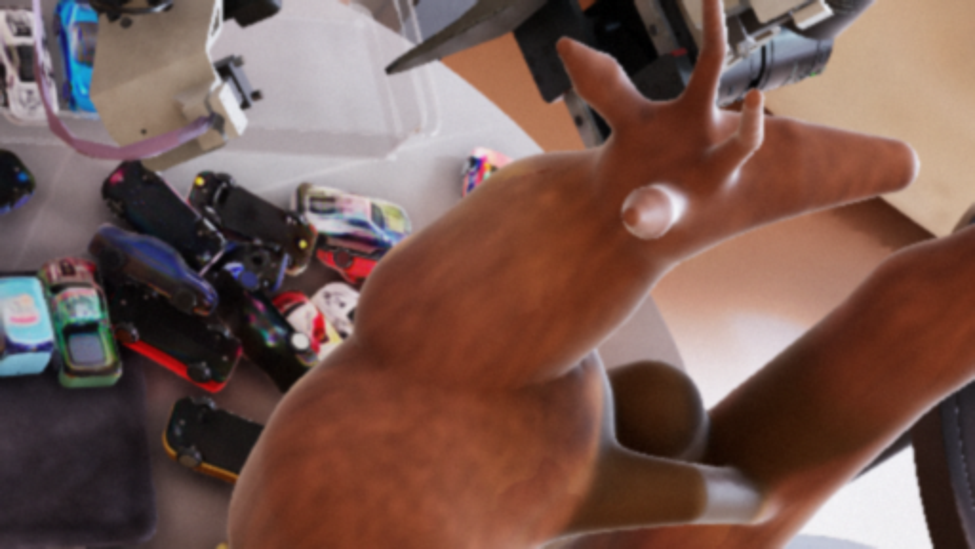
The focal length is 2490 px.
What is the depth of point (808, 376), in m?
0.896
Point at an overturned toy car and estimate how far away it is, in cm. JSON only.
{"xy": [162, 325], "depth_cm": 119.9}
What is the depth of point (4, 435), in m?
1.146
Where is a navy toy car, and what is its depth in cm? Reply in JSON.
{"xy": [105, 243], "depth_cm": 120.1}
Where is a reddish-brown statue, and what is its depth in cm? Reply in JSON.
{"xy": [465, 439], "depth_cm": 84.8}
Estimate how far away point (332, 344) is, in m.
1.233
